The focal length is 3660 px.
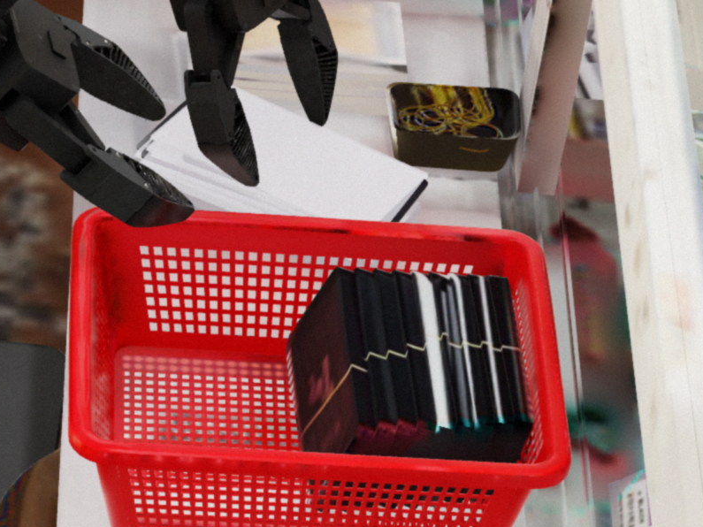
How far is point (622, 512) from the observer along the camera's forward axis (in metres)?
2.395

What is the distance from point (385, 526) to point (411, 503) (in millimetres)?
66

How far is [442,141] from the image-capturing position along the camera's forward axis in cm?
263.7

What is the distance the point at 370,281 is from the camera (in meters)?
2.426

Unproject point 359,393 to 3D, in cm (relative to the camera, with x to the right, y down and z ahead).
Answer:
(0.5, 8.3, 233.7)

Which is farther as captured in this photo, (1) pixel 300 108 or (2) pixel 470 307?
(1) pixel 300 108

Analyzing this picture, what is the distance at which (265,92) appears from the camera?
2.682 metres

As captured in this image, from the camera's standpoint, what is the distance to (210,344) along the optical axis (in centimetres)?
246.9

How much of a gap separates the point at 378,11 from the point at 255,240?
364mm

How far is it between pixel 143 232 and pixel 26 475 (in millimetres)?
474

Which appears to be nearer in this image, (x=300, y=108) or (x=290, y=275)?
(x=290, y=275)

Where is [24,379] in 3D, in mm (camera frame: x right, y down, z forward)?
(-278, 99, 3117)

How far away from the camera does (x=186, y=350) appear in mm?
2468

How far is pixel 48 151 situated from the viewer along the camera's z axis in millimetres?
2145

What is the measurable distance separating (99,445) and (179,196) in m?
0.164

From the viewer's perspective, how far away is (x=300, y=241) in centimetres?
243.2

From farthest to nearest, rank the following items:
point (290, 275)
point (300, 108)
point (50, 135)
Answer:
point (300, 108) → point (290, 275) → point (50, 135)

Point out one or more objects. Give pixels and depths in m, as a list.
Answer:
- red basket [102,301]: 2.415 m
